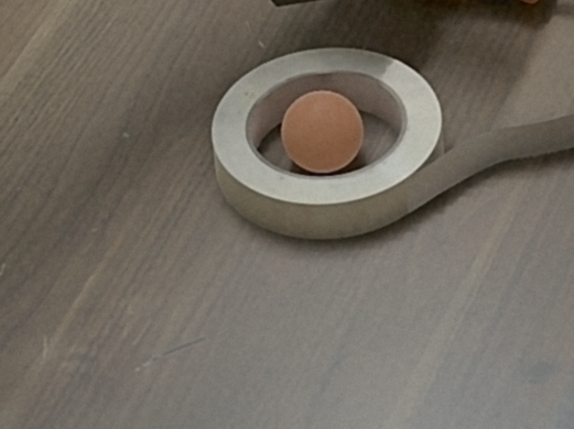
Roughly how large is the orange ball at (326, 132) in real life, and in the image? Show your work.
Actual size: about 4.1 cm
Edges: (281, 132), (363, 132)
Apparent size = 363 - 281 = 82 px
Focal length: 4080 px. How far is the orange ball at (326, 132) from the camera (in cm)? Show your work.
Depth = focal length * actual size / apparent size = 4080 * 4.1 / 82 = 204.0 cm
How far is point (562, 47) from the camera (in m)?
2.117
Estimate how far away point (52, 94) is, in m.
2.102
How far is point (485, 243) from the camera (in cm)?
200.9
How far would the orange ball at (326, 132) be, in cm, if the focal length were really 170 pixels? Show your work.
Depth = focal length * actual size / apparent size = 170 * 4.1 / 82 = 8.5 cm
